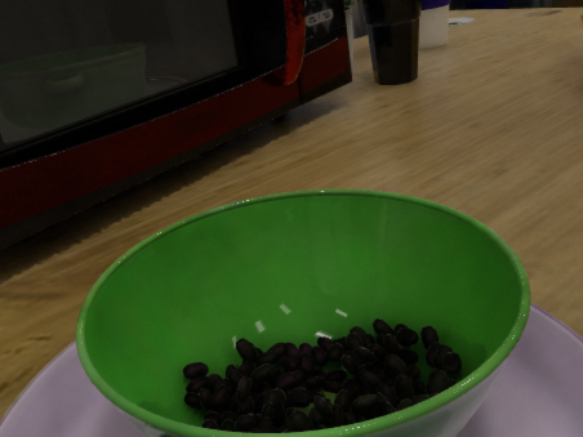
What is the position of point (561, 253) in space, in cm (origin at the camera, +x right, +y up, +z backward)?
(15.6, -2.0, -35.3)

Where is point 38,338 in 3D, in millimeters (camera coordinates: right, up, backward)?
(-148, -70, -335)

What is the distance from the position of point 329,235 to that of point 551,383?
113 mm

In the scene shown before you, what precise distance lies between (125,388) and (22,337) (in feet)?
0.526

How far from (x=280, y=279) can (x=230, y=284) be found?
0.025m

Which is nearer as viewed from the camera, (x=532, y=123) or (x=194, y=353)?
(x=194, y=353)

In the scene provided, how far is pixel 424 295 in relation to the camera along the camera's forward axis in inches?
10.33

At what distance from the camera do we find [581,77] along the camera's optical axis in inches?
26.60

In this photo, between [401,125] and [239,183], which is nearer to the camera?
[239,183]

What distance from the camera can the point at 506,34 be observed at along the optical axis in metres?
0.959

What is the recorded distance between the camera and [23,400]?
25.4 centimetres

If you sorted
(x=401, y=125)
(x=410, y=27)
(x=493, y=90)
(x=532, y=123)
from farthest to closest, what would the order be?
1. (x=410, y=27)
2. (x=493, y=90)
3. (x=401, y=125)
4. (x=532, y=123)

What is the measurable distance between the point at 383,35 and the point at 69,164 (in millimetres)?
457

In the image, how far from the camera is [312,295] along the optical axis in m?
0.290

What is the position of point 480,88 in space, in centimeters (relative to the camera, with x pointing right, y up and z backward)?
(21.8, 15.2, -69.2)

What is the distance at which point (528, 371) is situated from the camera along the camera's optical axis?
26.4cm

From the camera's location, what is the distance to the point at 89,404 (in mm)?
275

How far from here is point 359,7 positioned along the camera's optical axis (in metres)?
1.187

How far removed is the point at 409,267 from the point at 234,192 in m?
0.254

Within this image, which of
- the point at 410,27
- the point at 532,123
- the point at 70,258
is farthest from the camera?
the point at 410,27

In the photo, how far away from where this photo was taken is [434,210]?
259mm

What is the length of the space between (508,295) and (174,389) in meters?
0.136

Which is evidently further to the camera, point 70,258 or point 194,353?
point 70,258
